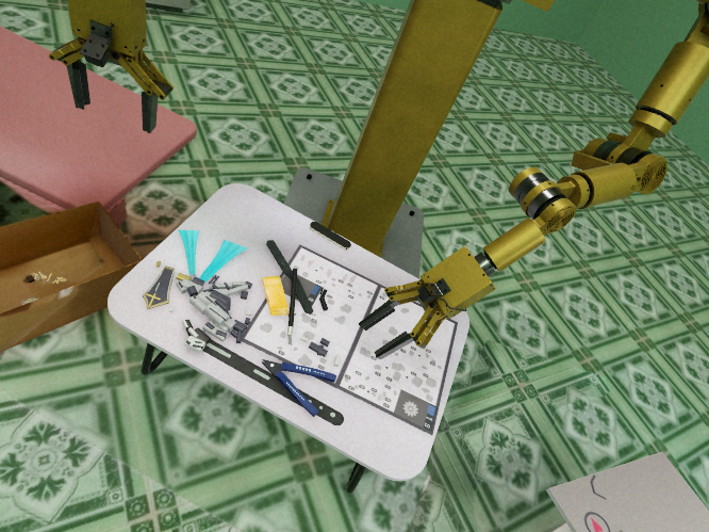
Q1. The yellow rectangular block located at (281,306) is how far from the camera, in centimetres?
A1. 88.9

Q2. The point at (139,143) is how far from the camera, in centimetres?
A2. 140.6

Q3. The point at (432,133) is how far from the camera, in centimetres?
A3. 108.7

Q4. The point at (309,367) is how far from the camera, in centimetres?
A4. 82.8

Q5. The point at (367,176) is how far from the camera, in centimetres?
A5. 119.7

